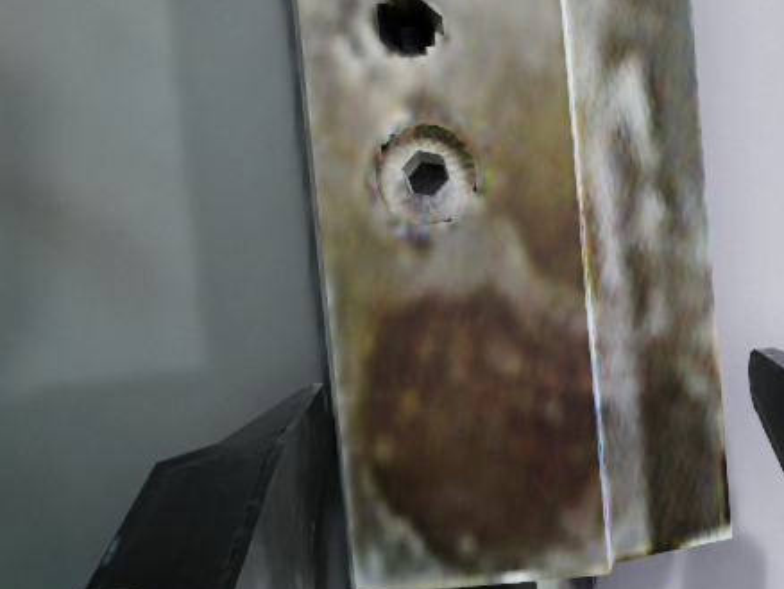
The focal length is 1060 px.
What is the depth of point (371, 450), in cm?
11.6
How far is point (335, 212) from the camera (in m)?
0.114
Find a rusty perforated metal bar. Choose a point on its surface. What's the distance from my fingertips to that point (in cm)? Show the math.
Where the fingertips would meet: at (538, 383), depth ≈ 14.1 cm
Rusty perforated metal bar: at (466, 258), depth ≈ 11.5 cm
Ahead = object depth - fingertip depth = 11.5 - 14.1 = -2.6 cm
Right of the fingertips ≈ -0.9 cm
Down from the fingertips ≈ -1.4 cm
Distance = sqrt(ahead^2 + right^2 + down^2) = sqrt((-2.6)^2 + (-0.9)^2 + (-1.4)^2) = 3.1 cm
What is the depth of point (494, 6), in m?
0.113
